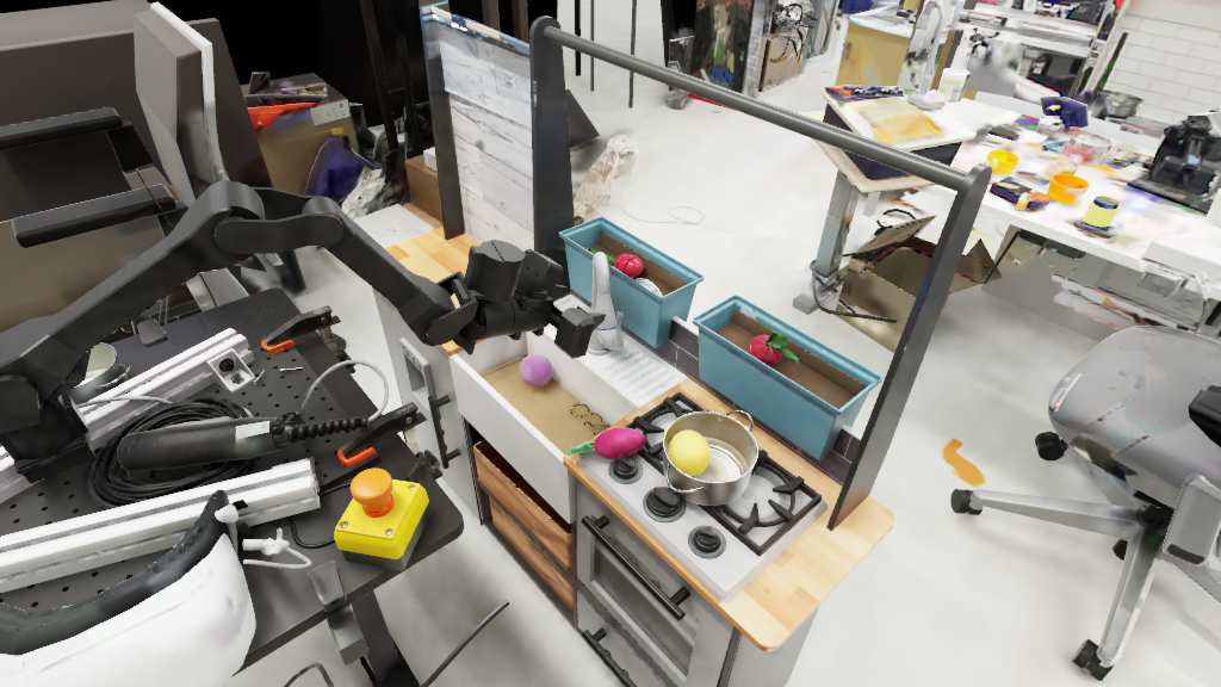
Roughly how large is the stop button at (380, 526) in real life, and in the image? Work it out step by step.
Real size ~ 9.1 cm
Edges: (367, 565), (397, 480)
Apparent size = sqrt((397 - 367)**2 + (565 - 480)**2) = 90 px
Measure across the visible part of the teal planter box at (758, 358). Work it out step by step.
Real size ~ 27.4 cm
Edges: (694, 317), (854, 421)
Apparent size = sqrt((854 - 694)**2 + (421 - 317)**2) = 191 px
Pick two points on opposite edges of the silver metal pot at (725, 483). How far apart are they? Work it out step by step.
Real size ~ 12.9 cm
Edges: (662, 458), (757, 458)
Apparent size = 757 - 662 = 95 px
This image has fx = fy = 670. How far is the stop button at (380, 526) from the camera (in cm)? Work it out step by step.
Depth = focal length * real size / apparent size = 670 * 9.1 / 90 = 67.7 cm
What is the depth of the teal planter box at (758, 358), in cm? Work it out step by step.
Depth = focal length * real size / apparent size = 670 * 27.4 / 191 = 96.1 cm
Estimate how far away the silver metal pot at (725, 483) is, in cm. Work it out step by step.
Depth = focal length * real size / apparent size = 670 * 12.9 / 95 = 91.0 cm
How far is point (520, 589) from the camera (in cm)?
146.8
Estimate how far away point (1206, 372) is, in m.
1.298
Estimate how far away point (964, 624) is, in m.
1.426
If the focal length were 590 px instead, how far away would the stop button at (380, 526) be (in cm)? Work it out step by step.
Depth = focal length * real size / apparent size = 590 * 9.1 / 90 = 59.7 cm
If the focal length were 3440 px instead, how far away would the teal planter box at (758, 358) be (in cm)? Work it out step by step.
Depth = focal length * real size / apparent size = 3440 * 27.4 / 191 = 493.5 cm
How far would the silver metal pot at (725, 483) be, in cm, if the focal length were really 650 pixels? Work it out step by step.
Depth = focal length * real size / apparent size = 650 * 12.9 / 95 = 88.3 cm
